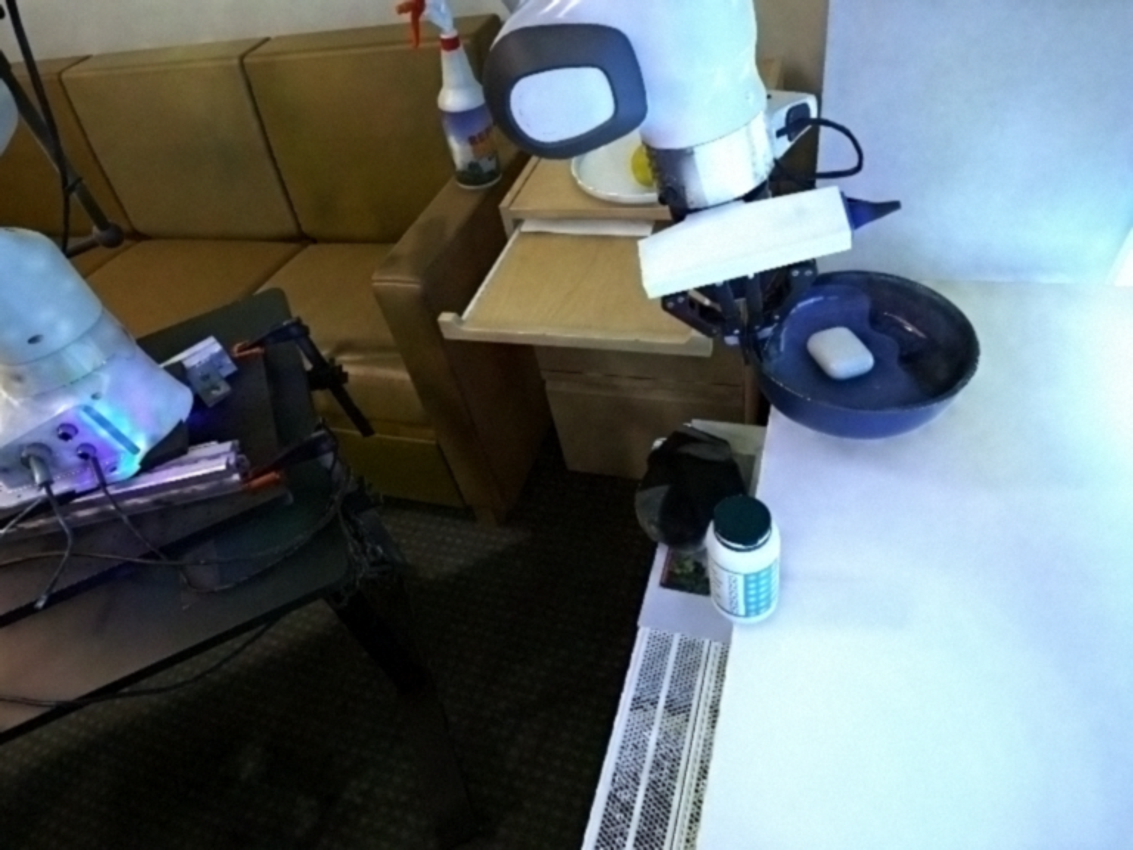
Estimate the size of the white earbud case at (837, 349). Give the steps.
True span ~ 5.7 cm
Edge pixels: (822, 330), (858, 376)
Span in pixels = sqrt((858 - 822)**2 + (376 - 330)**2) = 58 px
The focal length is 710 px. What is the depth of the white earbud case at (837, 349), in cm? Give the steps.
Depth = focal length * true span / span in pixels = 710 * 5.7 / 58 = 69.8 cm
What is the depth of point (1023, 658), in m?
0.492
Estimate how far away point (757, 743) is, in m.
0.485
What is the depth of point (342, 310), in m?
1.515
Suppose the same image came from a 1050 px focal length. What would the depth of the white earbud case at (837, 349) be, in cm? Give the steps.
Depth = focal length * true span / span in pixels = 1050 * 5.7 / 58 = 103.2 cm
